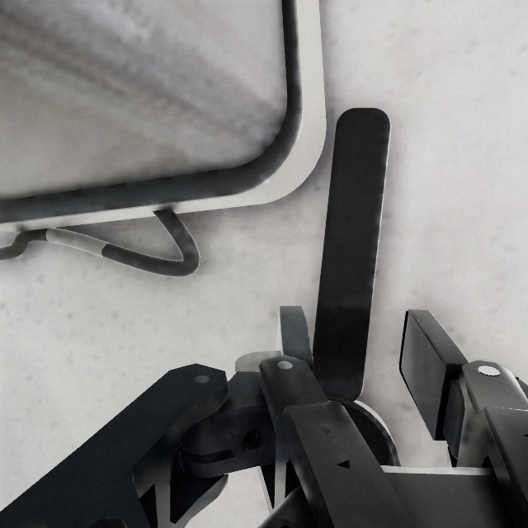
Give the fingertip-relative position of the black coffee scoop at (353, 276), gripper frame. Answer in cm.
Right by 0.1 cm, up by 1.7 cm and forward by 0.6 cm.
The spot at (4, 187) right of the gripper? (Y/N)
N.
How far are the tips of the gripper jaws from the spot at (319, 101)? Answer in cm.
Roughly 8.0 cm.
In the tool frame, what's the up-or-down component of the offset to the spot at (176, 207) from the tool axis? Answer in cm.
Up by 3.3 cm.
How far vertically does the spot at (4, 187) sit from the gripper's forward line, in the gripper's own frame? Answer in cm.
Up by 4.1 cm.
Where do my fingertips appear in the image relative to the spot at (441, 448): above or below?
Above.
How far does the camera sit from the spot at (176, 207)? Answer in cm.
Roughly 19.5 cm.
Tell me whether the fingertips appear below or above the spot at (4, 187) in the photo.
Below.
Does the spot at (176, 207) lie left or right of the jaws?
Left.
